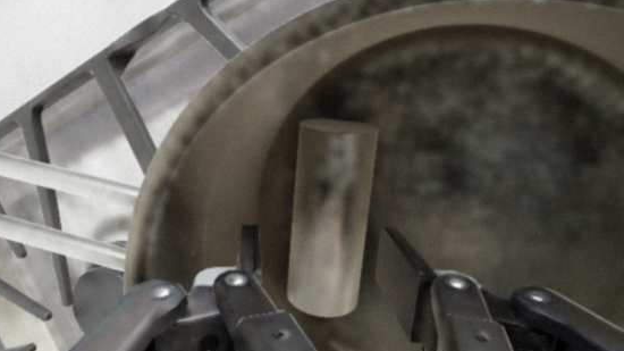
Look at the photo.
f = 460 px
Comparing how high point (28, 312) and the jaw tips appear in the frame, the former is lower.
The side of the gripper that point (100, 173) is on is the left.
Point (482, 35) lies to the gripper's right.
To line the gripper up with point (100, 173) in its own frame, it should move 13.7 centimetres left and 2.8 centimetres down.
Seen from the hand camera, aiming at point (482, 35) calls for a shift up.
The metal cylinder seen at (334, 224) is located 1.5 centimetres from the end effector's fingertips.
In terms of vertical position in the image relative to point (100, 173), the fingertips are further down.
